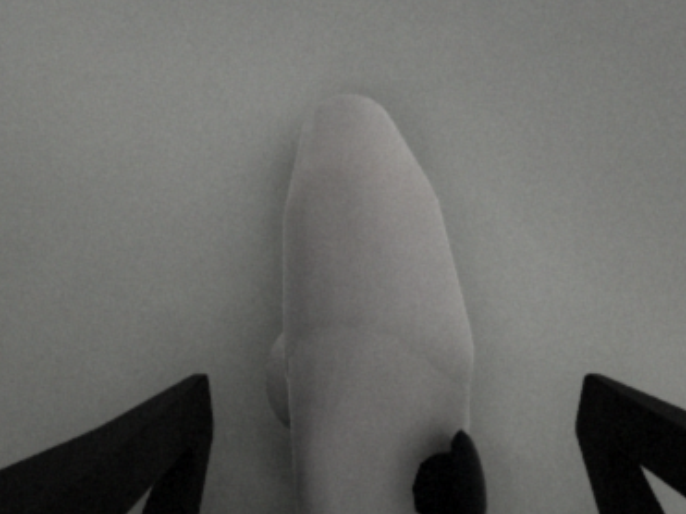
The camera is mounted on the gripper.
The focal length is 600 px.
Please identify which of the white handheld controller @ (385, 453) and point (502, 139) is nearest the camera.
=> white handheld controller @ (385, 453)
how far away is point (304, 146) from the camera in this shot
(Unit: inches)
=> 5.6
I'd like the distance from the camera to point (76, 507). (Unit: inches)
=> 2.6
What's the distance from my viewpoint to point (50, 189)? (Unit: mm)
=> 172
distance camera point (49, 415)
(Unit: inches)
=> 5.9
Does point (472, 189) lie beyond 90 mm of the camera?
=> Yes
